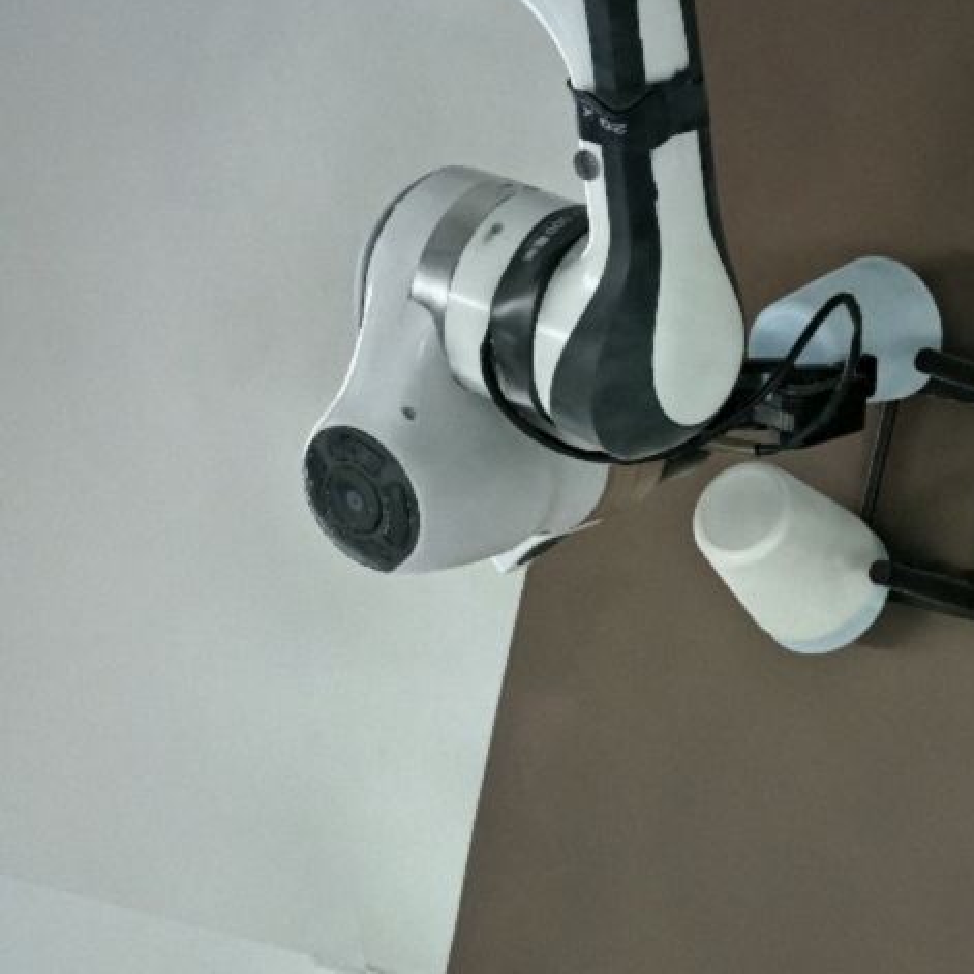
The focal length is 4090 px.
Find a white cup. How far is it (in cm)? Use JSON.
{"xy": [741, 515], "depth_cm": 205.8}
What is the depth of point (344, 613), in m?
2.356
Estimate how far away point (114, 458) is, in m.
2.467
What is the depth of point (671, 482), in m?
2.242
